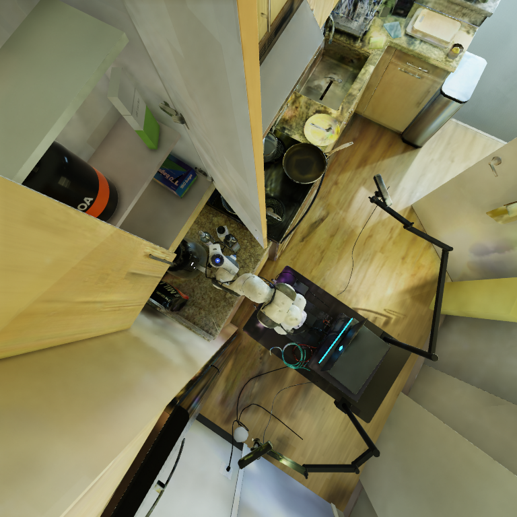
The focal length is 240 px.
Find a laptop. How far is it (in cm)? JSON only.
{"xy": [348, 363], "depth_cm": 159.8}
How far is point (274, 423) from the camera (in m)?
2.400
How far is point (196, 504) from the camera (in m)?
1.547
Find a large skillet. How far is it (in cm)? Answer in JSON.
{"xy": [300, 156], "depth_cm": 176.8}
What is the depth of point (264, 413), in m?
2.418
